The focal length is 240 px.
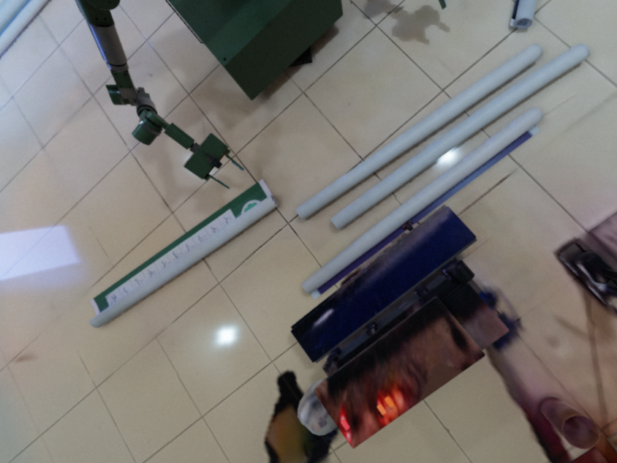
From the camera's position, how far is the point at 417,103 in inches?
35.50

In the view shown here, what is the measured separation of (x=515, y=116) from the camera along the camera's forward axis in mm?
792

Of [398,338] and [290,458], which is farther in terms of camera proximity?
[290,458]

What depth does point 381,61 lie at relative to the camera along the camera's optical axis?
3.149 feet

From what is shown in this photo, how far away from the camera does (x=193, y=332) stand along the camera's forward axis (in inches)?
43.44

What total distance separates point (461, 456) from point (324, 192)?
107.4 centimetres

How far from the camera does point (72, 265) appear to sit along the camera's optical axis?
1.336m

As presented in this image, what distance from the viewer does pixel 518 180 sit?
77.0 cm

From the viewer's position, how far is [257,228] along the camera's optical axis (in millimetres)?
1056

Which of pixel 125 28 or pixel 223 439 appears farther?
pixel 125 28

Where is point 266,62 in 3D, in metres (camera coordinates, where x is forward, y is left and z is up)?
(0.947, 0.140, 0.645)

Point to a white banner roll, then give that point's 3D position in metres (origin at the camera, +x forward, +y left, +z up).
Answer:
[360,205], at (0.888, -0.218, 0.097)

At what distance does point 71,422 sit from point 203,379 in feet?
2.464

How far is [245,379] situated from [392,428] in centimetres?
61.0

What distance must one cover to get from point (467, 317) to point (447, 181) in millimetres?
472

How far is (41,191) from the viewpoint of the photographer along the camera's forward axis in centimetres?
144.4

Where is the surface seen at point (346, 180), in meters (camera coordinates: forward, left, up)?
(0.909, -0.164, 0.197)

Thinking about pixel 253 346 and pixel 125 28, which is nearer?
pixel 253 346
